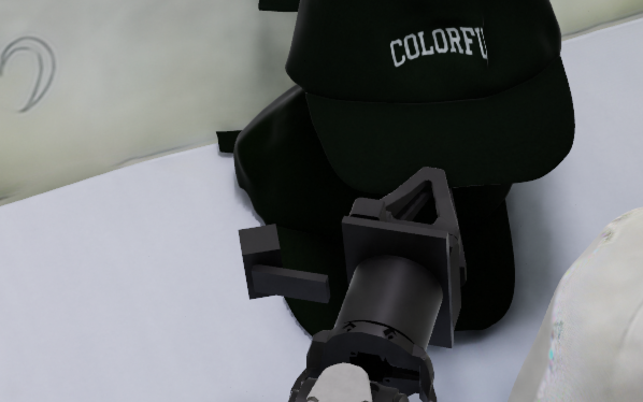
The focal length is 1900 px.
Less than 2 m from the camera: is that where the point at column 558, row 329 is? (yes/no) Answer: Yes.
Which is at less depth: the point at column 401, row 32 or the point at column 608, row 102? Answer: Of the point at column 608, row 102 and the point at column 401, row 32, the one nearer the lens is the point at column 401, row 32.
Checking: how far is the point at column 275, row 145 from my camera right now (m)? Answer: The distance from the camera to the point at column 275, row 145 is 1.40 m.
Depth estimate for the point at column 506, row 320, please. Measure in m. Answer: The estimated depth of the point at column 506, row 320 from the camera is 1.38 m.
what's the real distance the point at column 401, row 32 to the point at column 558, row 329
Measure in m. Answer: Measured point to point, the point at column 401, row 32 and the point at column 558, row 329 are 0.23 m apart.
